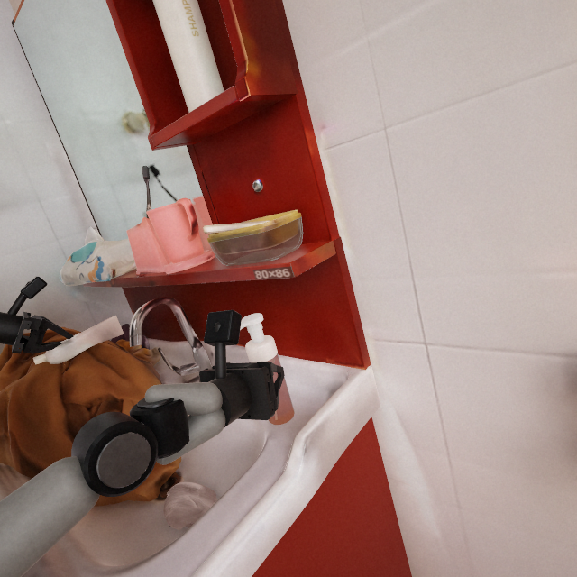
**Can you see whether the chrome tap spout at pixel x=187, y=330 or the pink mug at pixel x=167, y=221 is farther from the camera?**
chrome tap spout

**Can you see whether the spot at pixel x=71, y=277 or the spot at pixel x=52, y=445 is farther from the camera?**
spot at pixel x=71, y=277

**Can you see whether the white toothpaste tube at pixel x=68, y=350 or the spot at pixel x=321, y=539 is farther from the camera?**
white toothpaste tube at pixel x=68, y=350

